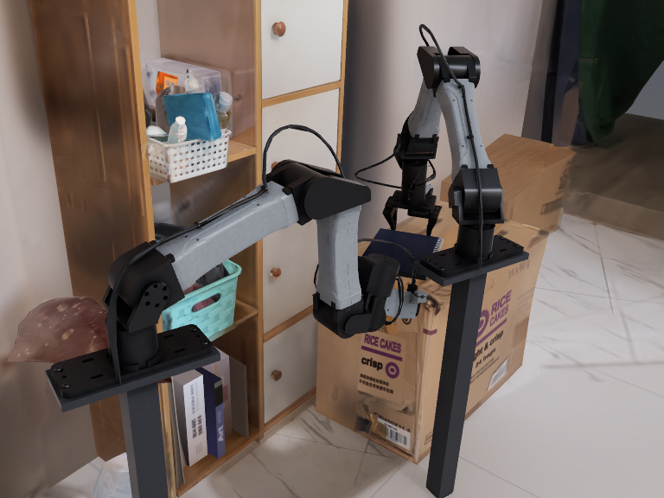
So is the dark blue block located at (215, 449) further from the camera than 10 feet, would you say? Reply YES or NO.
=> NO.
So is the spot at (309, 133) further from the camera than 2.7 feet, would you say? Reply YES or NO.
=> YES.
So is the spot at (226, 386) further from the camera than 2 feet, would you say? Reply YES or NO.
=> YES.
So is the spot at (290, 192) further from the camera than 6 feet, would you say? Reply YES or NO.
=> NO.
